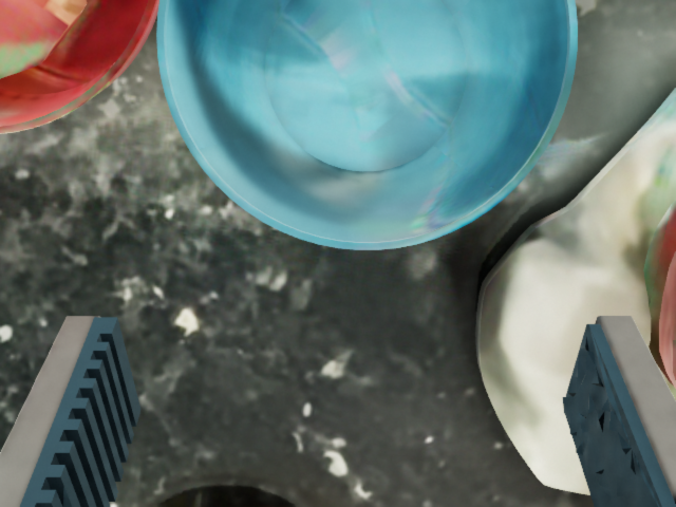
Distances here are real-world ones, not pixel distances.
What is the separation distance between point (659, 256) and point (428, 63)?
97 millimetres

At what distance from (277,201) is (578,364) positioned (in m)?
0.10

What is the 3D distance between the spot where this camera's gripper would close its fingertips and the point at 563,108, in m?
0.10

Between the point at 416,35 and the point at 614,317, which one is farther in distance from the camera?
the point at 416,35

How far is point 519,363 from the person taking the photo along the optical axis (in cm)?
23.8

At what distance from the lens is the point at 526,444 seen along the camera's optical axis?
0.25 meters

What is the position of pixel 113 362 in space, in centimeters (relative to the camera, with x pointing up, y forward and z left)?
(-1.8, 12.1, 3.8)

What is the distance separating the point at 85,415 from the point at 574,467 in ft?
0.63

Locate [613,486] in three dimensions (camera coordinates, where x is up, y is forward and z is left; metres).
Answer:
(-0.036, 0.111, -0.042)

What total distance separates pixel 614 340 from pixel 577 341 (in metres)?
0.12

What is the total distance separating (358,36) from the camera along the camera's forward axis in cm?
24.2

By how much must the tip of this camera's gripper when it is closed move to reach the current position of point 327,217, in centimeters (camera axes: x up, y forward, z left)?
(3.1, 7.9, 0.5)

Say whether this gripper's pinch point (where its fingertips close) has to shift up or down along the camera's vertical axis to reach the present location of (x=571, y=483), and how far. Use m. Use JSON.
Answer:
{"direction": "down", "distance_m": 0.060}

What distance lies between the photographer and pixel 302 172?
23.5 cm

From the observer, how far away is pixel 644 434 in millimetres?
105

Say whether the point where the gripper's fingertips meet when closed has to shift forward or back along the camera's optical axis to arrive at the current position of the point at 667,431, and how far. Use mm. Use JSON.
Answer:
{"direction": "back", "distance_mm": 26}

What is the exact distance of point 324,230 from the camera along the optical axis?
19.7cm

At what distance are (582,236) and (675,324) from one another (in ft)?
0.18

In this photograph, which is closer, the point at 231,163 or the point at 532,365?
the point at 231,163

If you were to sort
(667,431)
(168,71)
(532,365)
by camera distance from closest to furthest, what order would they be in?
(667,431)
(168,71)
(532,365)

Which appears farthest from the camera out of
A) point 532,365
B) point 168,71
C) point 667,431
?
point 532,365

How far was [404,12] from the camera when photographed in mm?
240

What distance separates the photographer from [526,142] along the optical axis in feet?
0.64

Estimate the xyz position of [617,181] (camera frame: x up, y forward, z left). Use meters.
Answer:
(0.024, 0.239, -0.093)

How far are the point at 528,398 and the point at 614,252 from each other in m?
0.06

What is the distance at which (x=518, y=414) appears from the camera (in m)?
0.25

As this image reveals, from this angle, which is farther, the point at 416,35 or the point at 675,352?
the point at 416,35
